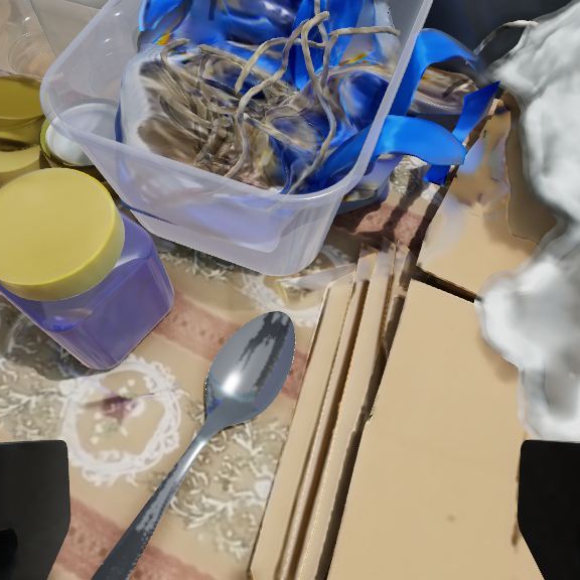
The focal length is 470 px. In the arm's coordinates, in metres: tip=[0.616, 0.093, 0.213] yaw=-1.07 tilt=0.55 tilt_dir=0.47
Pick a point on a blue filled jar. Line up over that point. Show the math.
Blue filled jar: at (110, 323)
Spot straight below the gripper: (279, 508)
Gap right in the picture ≈ -0.079 m
Gap up in the picture ≈ 0.076 m
Picture right, in the arm's axes = (cos(yaw), sin(yaw)) = (cos(-1.07), sin(-1.07)) = (0.480, -0.877)
Picture up, in the arm's axes = (-sin(yaw), cos(yaw)) = (0.877, 0.480)
Move = gap right · picture right + gap up · picture up = -0.079 · (0.480, -0.877) + 0.076 · (0.877, 0.480) = (0.029, 0.106) m
Goal = tip + move = (0.616, 0.093) + (0.029, 0.106) = (0.645, 0.199) m
Length of the move = √(0.029² + 0.106²) = 0.110 m
Lined up before the move (within 0.02 m)? 0.110 ≥ 0.02, so no
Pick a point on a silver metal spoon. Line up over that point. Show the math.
Silver metal spoon: at (258, 364)
Spot straight below the gripper: (279, 508)
Gap right in the picture ≈ -0.012 m
Gap up in the picture ≈ 0.070 m
Picture right, in the arm's axes = (cos(yaw), sin(yaw)) = (cos(-1.07), sin(-1.07)) = (0.480, -0.877)
Picture up, in the arm's axes = (-sin(yaw), cos(yaw)) = (0.877, 0.480)
Move = gap right · picture right + gap up · picture up = -0.012 · (0.480, -0.877) + 0.070 · (0.877, 0.480) = (0.056, 0.044) m
Goal = tip + move = (0.616, 0.093) + (0.056, 0.044) = (0.672, 0.137) m
Length of the move = √(0.056² + 0.044²) = 0.071 m
Lined up before the move (within 0.02 m)? 0.071 ≥ 0.02, so no
